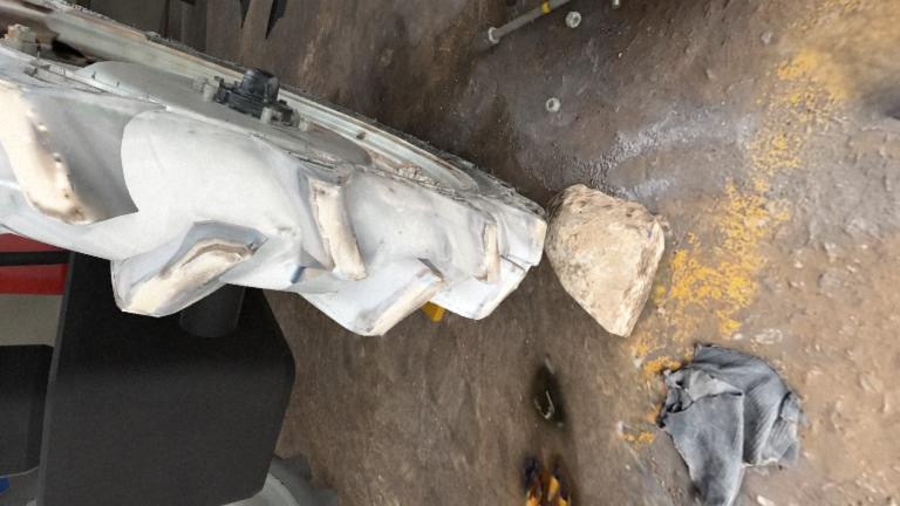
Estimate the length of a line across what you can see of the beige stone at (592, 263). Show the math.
Real span: about 15.2 cm
Opposite edges: (578, 303), (616, 197)
Apparent span = sqrt((616 - 578)^2 + (303 - 197)^2) = 113 px
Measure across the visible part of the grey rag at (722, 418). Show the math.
Real span: about 15.2 cm
Opposite edges: (679, 461), (773, 370)
Apparent span = sqrt((773 - 679)^2 + (461 - 370)^2) = 131 px
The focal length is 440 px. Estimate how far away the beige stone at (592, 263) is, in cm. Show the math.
Depth = focal length * real span / apparent span = 440 * 15.2 / 113 = 59.2 cm
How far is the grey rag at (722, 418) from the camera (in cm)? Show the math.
Depth = focal length * real span / apparent span = 440 * 15.2 / 131 = 51.1 cm
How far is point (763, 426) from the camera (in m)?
0.475
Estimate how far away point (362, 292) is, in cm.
34.5
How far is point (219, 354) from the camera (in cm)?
66.4
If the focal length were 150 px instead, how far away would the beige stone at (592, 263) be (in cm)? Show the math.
Depth = focal length * real span / apparent span = 150 * 15.2 / 113 = 20.2 cm
